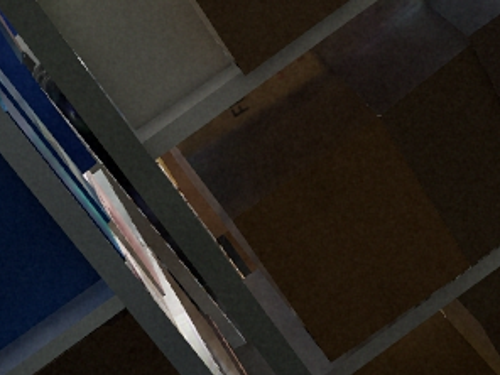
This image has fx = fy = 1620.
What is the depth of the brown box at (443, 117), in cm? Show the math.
True size: about 14.3 cm
Edges: (400, 150), (491, 83)
Apparent size = sqrt((491 - 400)^2 + (150 - 83)^2) = 113 px
Depth = focal length * true size / apparent size = 1620 * 14.3 / 113 = 205.0 cm
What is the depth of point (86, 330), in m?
2.007
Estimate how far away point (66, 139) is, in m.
2.188
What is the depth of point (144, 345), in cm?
229.3
